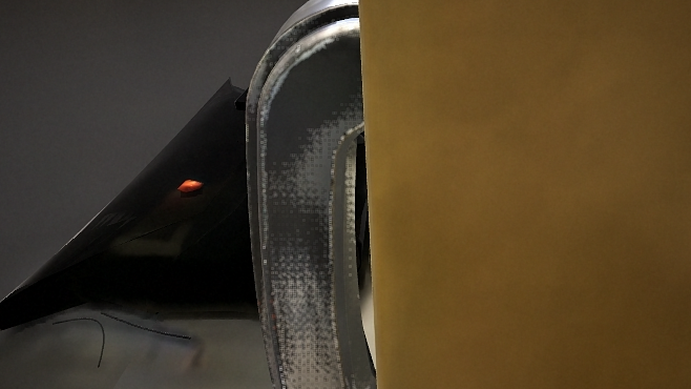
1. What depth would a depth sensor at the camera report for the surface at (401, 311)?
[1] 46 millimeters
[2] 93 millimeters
2
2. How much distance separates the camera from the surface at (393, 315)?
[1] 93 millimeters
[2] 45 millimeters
1
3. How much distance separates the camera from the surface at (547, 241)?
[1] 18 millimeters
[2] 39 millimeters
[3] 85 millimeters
3
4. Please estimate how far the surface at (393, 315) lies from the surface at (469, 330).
8 millimeters
